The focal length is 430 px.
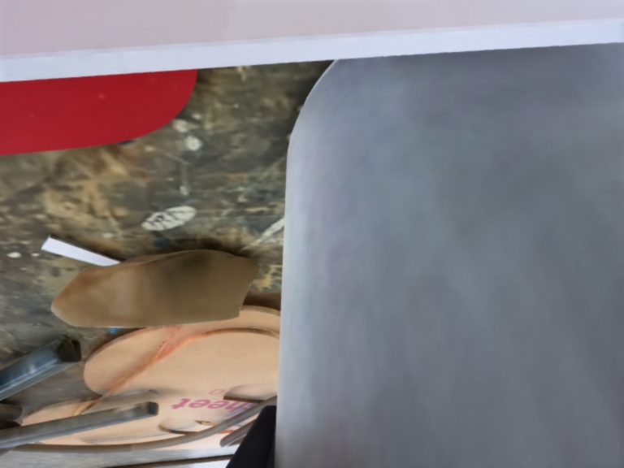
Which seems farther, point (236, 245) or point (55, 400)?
point (55, 400)

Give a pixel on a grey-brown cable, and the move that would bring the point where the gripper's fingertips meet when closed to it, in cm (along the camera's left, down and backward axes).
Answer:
(177, 440), offset (10.9, 12.4, -25.2)

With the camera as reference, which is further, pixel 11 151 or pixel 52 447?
pixel 52 447

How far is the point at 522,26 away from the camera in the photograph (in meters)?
0.049

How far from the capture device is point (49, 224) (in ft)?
0.516

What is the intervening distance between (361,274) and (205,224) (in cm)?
11.6

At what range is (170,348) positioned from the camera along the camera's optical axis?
237mm

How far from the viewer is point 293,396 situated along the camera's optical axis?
6.7 cm

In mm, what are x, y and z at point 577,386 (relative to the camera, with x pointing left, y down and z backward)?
(-24, 14, -39)

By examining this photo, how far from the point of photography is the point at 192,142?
13.4 centimetres

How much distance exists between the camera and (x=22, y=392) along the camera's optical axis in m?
0.294

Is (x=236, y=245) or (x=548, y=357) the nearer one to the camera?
(x=548, y=357)

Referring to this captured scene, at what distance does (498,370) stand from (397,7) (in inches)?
1.66

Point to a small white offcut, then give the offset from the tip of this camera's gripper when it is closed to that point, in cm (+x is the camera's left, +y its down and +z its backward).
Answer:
[71,249], offset (9.1, -4.0, -6.2)

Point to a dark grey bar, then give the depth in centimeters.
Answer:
(15,434), 28.0 centimeters

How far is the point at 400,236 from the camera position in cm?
6.0

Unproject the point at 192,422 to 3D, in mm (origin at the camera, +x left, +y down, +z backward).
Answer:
(103, 162, -371)

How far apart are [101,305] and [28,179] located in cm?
4.9

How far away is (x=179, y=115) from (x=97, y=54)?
82 mm

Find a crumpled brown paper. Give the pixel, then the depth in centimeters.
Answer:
[107, 288], 15.4 centimeters

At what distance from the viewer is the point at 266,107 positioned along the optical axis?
126mm
